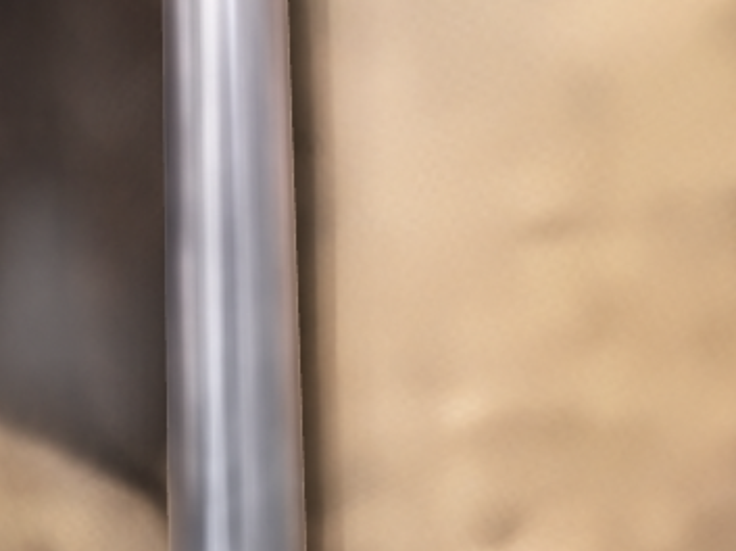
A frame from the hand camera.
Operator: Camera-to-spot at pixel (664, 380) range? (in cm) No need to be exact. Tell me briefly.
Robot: It's about 9 centimeters away.
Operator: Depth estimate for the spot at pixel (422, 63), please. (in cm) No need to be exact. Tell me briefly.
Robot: The camera is 9 centimeters from the spot at pixel (422, 63).
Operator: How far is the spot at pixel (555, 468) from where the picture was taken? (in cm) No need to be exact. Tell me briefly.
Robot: That's 9 centimeters.
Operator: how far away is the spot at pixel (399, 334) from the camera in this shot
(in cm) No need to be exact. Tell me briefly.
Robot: 9 centimeters.
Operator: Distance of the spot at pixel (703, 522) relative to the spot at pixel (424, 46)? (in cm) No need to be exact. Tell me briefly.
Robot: Close to 6 centimeters.
